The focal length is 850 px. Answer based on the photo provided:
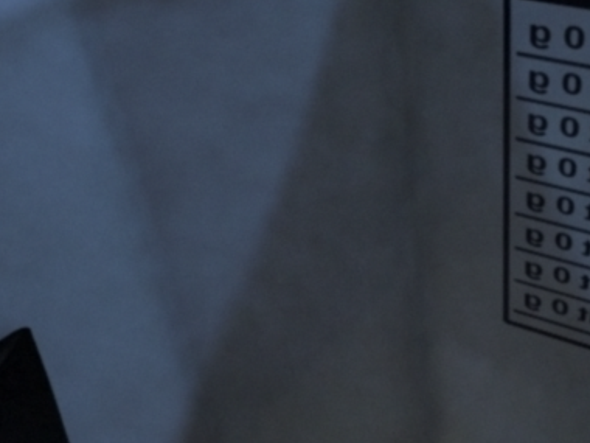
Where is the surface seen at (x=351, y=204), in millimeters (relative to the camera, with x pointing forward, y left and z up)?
(87, -6, 2)

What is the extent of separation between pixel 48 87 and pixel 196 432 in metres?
0.05

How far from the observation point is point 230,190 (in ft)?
0.27

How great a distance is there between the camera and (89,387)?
84 millimetres

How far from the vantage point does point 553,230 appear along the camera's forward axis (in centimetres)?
8.0

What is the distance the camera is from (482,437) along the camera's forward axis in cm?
10.6

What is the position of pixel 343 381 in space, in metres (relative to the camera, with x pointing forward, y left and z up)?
(0.102, -0.006, -0.018)

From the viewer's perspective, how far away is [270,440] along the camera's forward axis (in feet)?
0.34

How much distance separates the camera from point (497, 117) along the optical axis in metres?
0.08

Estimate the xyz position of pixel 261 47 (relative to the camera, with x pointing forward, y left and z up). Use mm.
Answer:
(75, 3, 15)

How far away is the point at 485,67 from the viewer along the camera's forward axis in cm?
7.3

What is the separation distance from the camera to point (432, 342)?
100 millimetres

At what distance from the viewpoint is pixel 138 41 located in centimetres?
7.2
